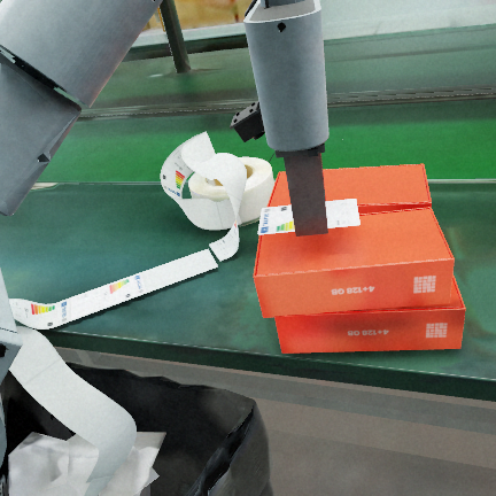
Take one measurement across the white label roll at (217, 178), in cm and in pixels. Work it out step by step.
Physical size ~ 15.9 cm
Edge pixels: (187, 140), (253, 222)
Size in the image = sqrt((253 - 187)**2 + (222 - 140)**2) = 105 px
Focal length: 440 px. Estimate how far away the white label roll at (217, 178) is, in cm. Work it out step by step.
Depth = focal length * physical size / size in the image = 440 * 15.9 / 105 = 66.6 cm
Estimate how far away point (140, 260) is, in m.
0.657
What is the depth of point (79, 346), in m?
0.556
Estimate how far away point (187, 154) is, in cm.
64.5
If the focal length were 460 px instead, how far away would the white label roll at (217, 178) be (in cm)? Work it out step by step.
Depth = focal length * physical size / size in the image = 460 * 15.9 / 105 = 69.7 cm
